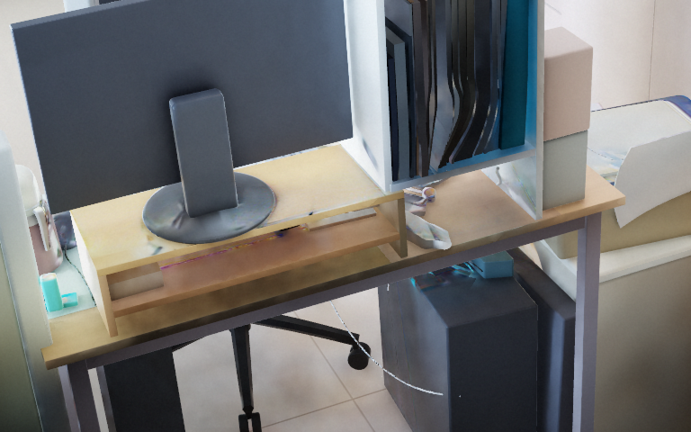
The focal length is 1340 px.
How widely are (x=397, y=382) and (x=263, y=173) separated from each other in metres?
0.890

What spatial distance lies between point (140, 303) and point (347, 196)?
14.24 inches

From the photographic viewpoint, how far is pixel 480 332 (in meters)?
2.525

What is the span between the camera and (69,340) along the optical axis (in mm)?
2043

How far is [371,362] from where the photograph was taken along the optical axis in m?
3.144

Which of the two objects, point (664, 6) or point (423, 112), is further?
point (664, 6)

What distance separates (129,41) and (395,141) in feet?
1.430

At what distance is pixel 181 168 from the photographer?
2013mm

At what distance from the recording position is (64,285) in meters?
2.172

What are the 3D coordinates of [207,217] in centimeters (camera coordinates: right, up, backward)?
(-21.1, -0.2, -205.1)

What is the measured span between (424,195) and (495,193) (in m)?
0.127

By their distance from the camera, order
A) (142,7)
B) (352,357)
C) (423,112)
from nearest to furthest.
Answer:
(142,7)
(423,112)
(352,357)

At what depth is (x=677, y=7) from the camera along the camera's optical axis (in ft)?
10.509

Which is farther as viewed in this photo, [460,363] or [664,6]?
[664,6]

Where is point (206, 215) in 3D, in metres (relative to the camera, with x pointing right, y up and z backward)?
(-0.213, 0.001, -2.054)

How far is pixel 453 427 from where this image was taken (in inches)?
103.26

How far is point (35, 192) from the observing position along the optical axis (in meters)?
2.144
